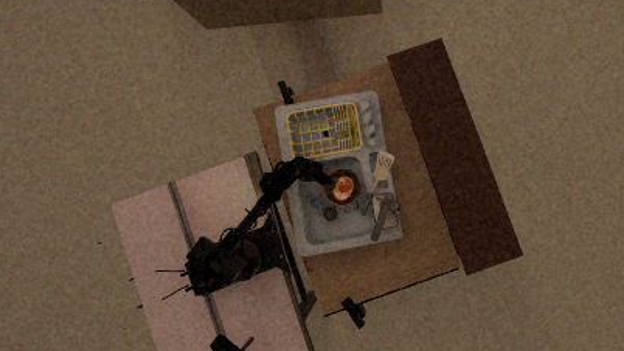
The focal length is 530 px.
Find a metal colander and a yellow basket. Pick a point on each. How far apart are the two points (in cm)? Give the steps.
Metal colander: pixel (334, 174), depth ≈ 139.7 cm
Yellow basket: pixel (348, 104), depth ≈ 138.0 cm
Offset in the image plane ≈ 18.7 cm
Depth offset = 139.7 - 138.0 = 1.7 cm
Distance = √(offset in the image plane² + depth offset²) = √(18.7² + 1.7²) = 18.8 cm
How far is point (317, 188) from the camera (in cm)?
141.4
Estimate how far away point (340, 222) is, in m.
1.41
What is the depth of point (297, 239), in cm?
134.0
